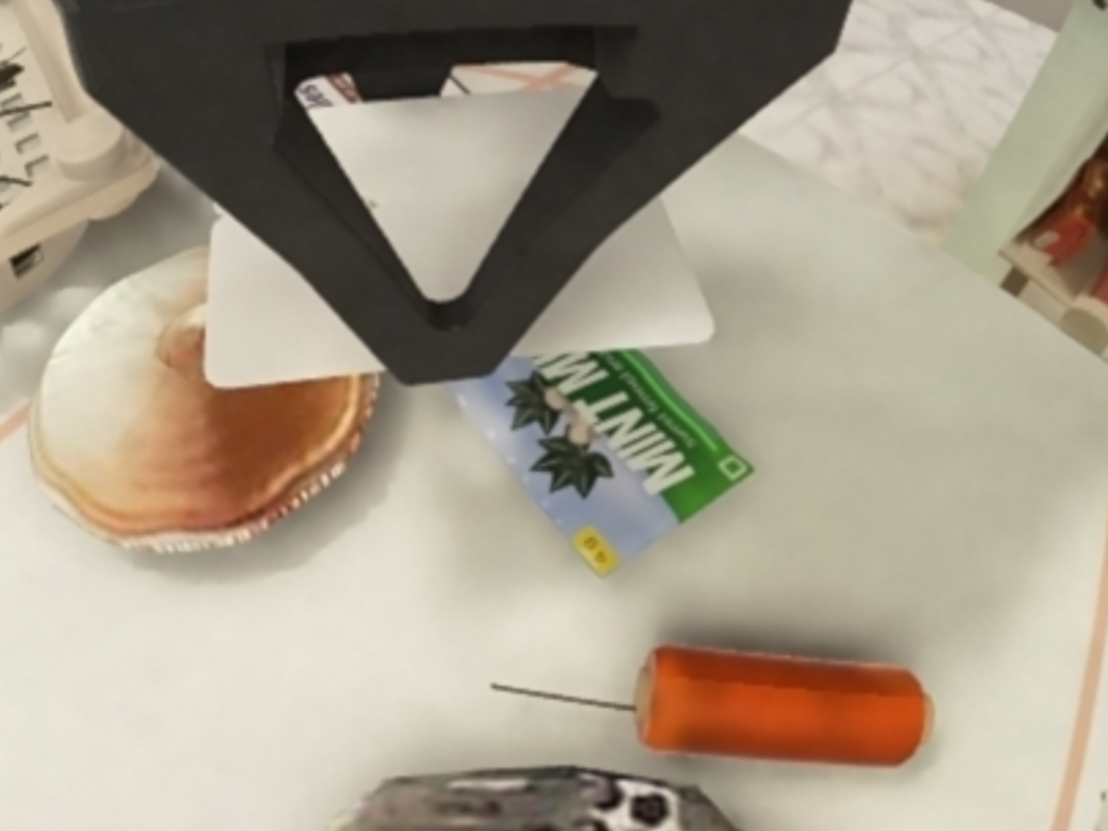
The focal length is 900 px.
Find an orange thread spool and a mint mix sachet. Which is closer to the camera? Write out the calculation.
Orange thread spool: pixel (878, 700), depth ≈ 15.7 cm
Mint mix sachet: pixel (574, 412), depth ≈ 19.8 cm
Depths: 15.7 < 19.8
Answer: orange thread spool
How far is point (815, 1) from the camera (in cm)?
6.8
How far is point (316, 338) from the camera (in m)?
0.129
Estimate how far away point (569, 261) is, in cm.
10.9
